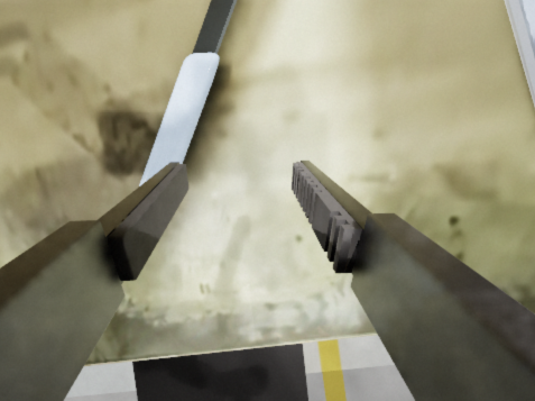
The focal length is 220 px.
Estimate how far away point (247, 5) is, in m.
0.168
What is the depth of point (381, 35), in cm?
16.5
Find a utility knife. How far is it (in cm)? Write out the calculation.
Position in the image: (210, 43)
Opposite edges: (174, 86), (206, 97)
Span in the image = √((206 − 174)² + (97 − 86)²) = 34 px
Physical span ≈ 2.4 cm
Distance = focal length × physical span / span in the image = 220 × 2.4 / 34 = 15.5 cm
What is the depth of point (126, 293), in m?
0.183
